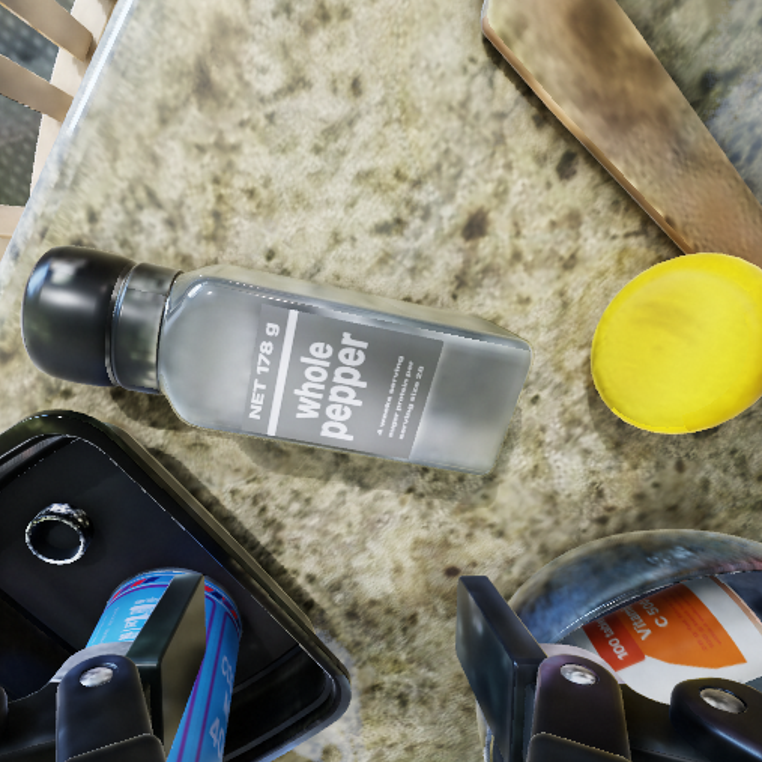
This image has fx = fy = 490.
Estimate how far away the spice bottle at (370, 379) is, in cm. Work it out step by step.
Physical size: about 12.6 cm
Opposite edges: (160, 335), (516, 410)
Size in pixels = sqrt((516 - 160)^2 + (410 - 335)^2) = 364 px
Distance = focal length * physical size / size in pixels = 490 * 12.6 / 364 = 17.0 cm
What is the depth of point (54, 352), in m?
0.167
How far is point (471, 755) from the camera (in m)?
0.329
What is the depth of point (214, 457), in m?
0.241
